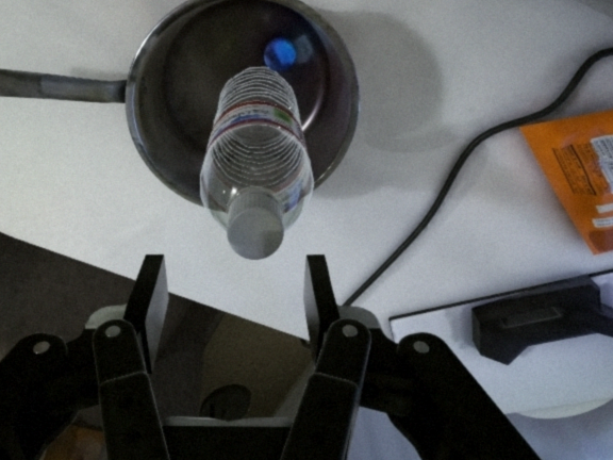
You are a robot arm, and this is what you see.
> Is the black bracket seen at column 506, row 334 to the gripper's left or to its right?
Right.
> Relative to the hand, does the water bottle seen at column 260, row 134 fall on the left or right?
Right.
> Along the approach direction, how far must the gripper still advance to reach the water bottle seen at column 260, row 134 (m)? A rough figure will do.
0.08 metres.
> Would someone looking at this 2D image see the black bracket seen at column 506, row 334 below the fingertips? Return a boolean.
True.
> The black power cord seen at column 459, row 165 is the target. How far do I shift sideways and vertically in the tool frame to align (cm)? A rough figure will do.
Right by 19 centimetres, then down by 5 centimetres.
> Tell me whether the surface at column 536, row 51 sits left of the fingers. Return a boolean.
False
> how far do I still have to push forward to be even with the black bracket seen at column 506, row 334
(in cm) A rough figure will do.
22 centimetres.
